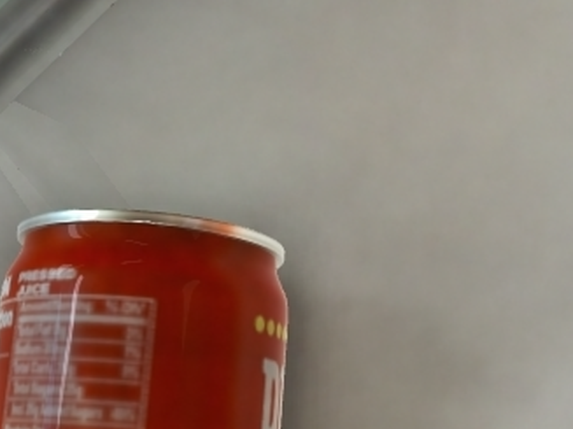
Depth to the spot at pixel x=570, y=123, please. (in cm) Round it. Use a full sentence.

The spot at pixel x=570, y=123 has a depth from the camera of 28 cm.

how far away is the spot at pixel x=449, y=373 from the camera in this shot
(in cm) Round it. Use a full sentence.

The distance from the camera to the spot at pixel x=449, y=373 is 27 cm.

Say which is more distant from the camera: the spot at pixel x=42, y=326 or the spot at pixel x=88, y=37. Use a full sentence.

Given the spot at pixel x=42, y=326 and the spot at pixel x=88, y=37, the farther one from the lens is the spot at pixel x=88, y=37.

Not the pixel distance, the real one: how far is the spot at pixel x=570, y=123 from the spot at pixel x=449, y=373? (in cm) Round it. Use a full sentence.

The straight-line distance between the spot at pixel x=570, y=123 and the spot at pixel x=449, y=373 is 7 cm.

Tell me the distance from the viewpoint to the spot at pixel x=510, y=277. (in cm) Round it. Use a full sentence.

From the lens, the spot at pixel x=510, y=277 is about 28 cm away.

